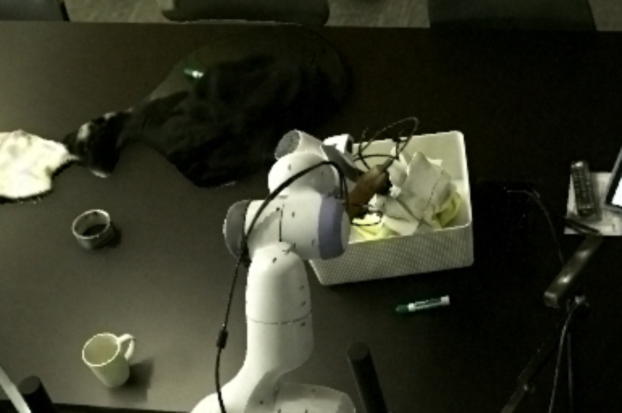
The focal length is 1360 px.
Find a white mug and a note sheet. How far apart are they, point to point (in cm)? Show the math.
White mug: at (107, 360), depth ≈ 302.1 cm
Note sheet: at (608, 221), depth ≈ 316.4 cm
Offset across the image ≈ 116.1 cm
Depth offset = 316.4 − 302.1 = 14.3 cm
Total distance = √(offset across the image² + depth offset²) = √(116.1² + 14.3²) = 117.0 cm
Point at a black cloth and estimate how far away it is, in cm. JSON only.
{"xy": [215, 94], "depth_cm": 354.8}
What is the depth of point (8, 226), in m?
3.368
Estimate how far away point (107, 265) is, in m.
3.247
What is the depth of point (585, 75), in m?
3.503
